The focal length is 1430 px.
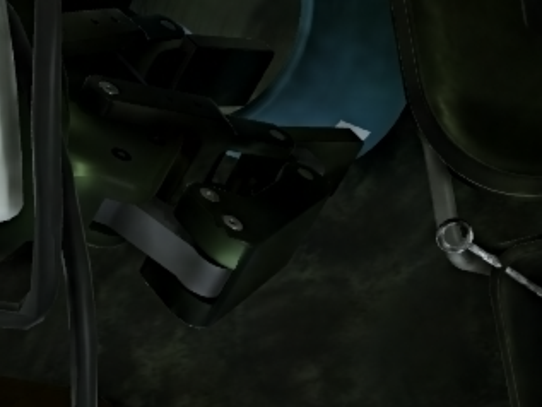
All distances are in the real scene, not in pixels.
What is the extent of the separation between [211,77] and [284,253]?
0.083 m

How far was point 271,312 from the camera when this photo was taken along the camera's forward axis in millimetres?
536

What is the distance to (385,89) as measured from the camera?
1.606 feet

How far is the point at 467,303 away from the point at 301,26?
12.0 centimetres

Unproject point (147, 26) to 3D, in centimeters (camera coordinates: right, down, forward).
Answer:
(-3.5, -5.0, 40.9)

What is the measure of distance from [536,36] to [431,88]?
4.5cm

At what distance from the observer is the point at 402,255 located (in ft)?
1.679

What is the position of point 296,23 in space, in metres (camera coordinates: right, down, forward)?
(0.010, -0.067, 0.534)

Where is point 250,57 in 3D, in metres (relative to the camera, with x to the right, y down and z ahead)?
(-0.006, -0.045, 0.442)

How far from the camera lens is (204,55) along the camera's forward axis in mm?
426

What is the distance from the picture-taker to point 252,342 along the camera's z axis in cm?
53.9

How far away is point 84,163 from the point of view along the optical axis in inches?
13.09

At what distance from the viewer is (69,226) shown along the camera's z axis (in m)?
0.256

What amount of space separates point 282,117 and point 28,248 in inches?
6.97

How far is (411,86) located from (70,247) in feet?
0.328

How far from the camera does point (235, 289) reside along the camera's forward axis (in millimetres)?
345

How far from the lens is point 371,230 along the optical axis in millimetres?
519

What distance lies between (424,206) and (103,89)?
0.187 m
